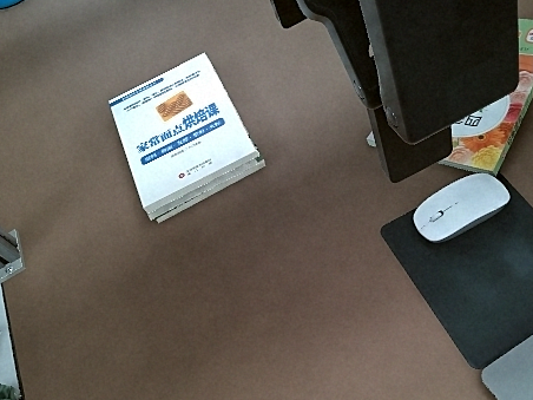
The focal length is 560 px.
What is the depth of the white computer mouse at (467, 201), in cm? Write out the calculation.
Real span: about 11.3 cm
Edges: (417, 229), (502, 183)
Span in pixels = sqrt((502 - 417)^2 + (229 - 183)^2) = 97 px
Distance = focal length * real span / span in pixels = 560 * 11.3 / 97 = 65.2 cm
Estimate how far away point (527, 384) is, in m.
0.535
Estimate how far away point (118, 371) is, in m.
0.675
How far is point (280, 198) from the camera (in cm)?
74.6
